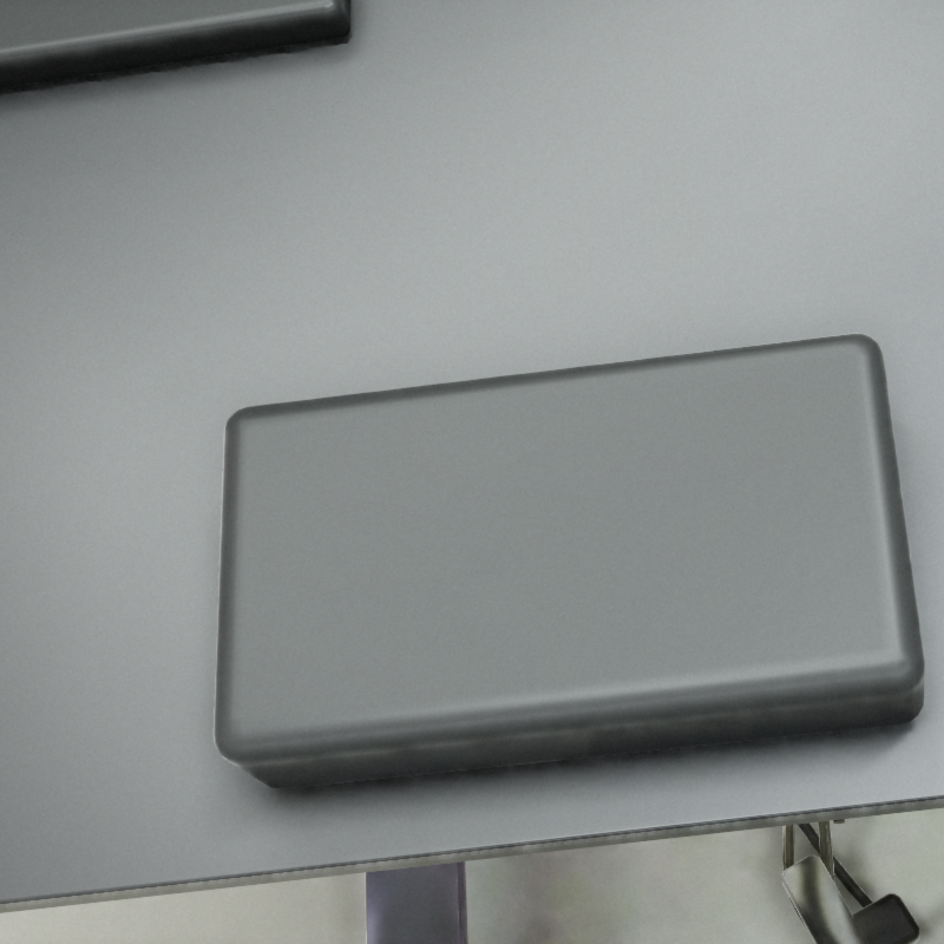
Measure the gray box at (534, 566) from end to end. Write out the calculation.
Real span ≈ 19.7 cm
Opposite edges: (218, 602), (906, 525)
Apparent span = √((906 − 218)² + (602 − 525)²) = 692 px
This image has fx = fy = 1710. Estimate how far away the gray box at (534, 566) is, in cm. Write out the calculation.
Depth = focal length × real span ÷ apparent span = 1710 × 19.7 ÷ 692 = 48.7 cm
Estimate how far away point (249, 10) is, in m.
0.608
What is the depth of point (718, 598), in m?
0.471
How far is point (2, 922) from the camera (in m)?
1.360
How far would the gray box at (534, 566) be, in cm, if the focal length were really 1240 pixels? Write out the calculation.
Depth = focal length × real span ÷ apparent span = 1240 × 19.7 ÷ 692 = 35.3 cm
